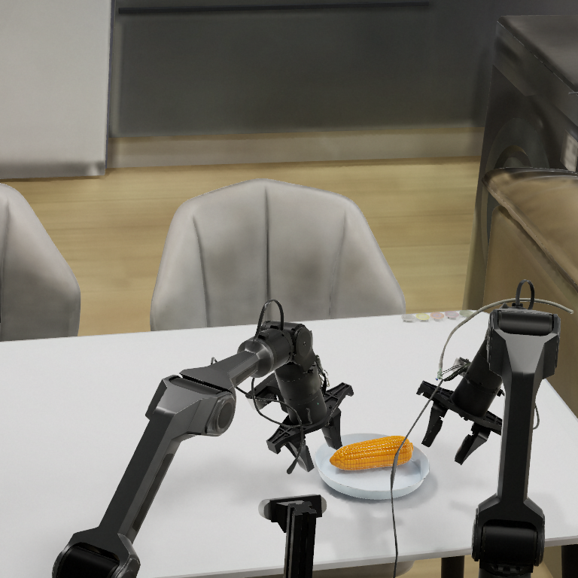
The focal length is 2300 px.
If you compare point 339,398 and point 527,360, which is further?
point 339,398

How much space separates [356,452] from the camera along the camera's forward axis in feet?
11.607

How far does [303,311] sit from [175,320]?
25.8cm

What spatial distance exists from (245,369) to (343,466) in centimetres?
40.2

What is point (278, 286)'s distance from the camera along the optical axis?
4188mm

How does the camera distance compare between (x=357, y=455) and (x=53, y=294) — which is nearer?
(x=357, y=455)

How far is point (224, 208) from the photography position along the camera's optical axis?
13.636 feet

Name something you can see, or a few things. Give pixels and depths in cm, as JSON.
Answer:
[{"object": "orange corn", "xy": [378, 453], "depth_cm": 354.5}]

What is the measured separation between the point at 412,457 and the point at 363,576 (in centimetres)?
37.8

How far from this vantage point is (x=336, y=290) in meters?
4.162

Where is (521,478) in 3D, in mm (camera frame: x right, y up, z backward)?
(315, -257, -3123)

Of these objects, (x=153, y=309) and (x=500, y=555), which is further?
(x=153, y=309)

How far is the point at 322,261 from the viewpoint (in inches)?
164.27

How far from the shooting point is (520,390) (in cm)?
310.3

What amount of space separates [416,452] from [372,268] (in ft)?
2.029

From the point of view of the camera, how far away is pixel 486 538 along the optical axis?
3.132 metres

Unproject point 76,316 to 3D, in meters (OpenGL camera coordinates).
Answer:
(-0.379, -0.049, -4.097)

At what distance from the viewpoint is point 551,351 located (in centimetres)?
312.6
